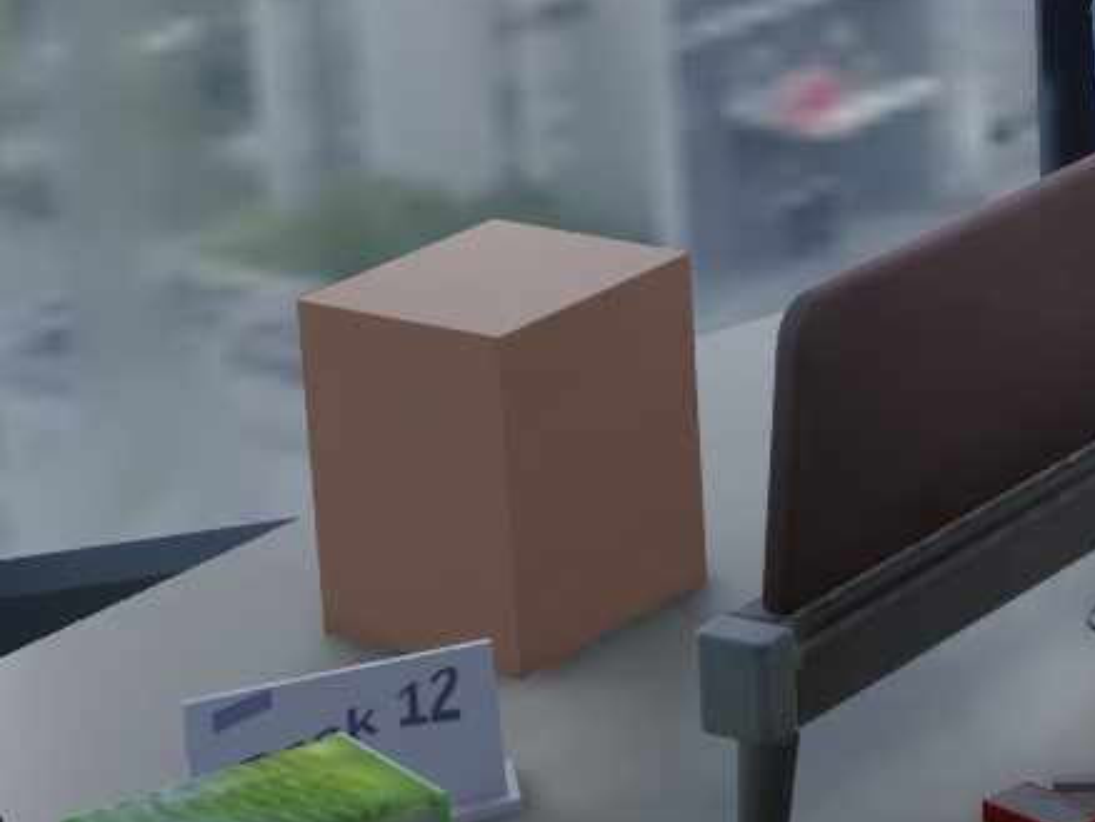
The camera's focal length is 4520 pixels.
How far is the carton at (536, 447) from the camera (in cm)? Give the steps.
Actual span ≈ 25.7 cm
Edge pixels: (310, 460), (699, 439)
Span in the image = √((699 - 310)² + (460 - 439)²) = 390 px
Distance = focal length · actual span / span in the image = 4520 · 25.7 / 390 = 297.9 cm
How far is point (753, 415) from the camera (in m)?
3.342
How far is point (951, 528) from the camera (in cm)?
270.2
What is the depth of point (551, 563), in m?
2.880
